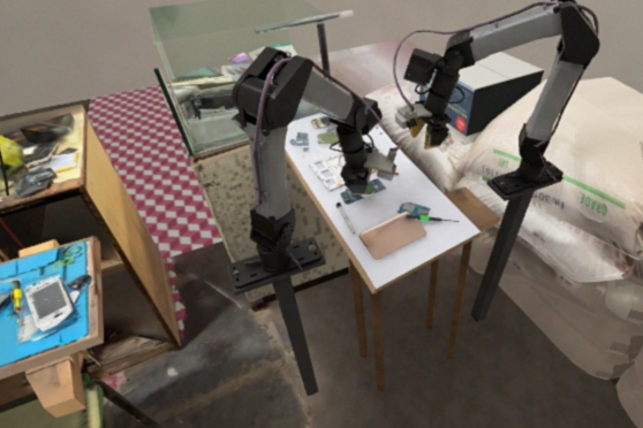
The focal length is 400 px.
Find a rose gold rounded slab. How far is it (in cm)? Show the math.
Position in the image: (391, 230)
Edge pixels: (366, 247), (418, 222)
Size in pixels = sqrt((418 - 366)**2 + (247 - 222)**2) = 58 px
Physical size ~ 15.3 cm
Distance = focal length * physical size / size in pixels = 400 * 15.3 / 58 = 105.5 cm
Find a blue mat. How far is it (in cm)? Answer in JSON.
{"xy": [0, 345], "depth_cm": 73.8}
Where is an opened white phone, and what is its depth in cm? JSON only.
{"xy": [54, 299], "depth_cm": 79.4}
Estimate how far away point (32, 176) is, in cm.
105.5
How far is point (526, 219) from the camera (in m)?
1.29
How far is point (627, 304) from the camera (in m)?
1.14
